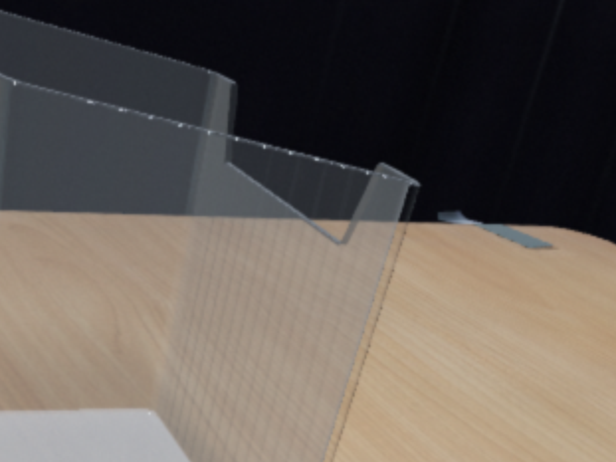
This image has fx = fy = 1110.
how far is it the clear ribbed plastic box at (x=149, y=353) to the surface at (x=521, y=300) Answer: 33.2 centimetres
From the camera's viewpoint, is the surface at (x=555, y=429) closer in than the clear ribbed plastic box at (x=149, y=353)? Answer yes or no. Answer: no
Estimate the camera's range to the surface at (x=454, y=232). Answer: 60.6 centimetres
